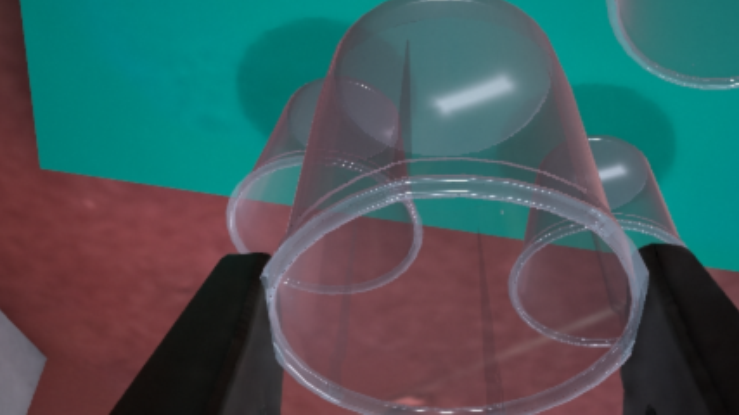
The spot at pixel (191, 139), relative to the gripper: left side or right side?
Left.
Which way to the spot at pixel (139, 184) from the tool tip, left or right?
Left.
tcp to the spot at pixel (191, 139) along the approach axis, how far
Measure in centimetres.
12 cm.
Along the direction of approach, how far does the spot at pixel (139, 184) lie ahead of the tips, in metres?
0.12 m.
